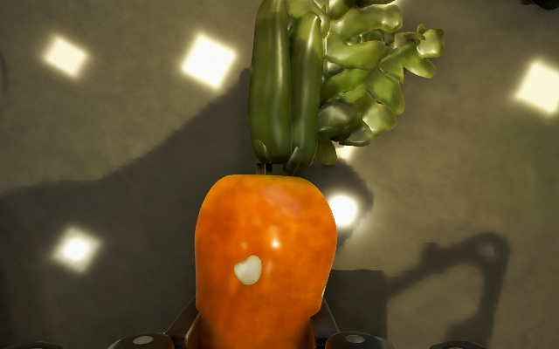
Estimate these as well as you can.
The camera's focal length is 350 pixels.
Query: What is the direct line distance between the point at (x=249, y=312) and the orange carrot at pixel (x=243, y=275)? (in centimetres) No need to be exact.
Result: 1
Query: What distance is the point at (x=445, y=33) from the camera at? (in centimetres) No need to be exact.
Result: 15
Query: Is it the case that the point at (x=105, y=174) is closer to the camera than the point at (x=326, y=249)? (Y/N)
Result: N
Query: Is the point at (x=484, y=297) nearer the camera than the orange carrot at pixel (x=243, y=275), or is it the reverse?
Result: orange carrot at pixel (x=243, y=275)
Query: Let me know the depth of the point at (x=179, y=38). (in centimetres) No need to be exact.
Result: 15
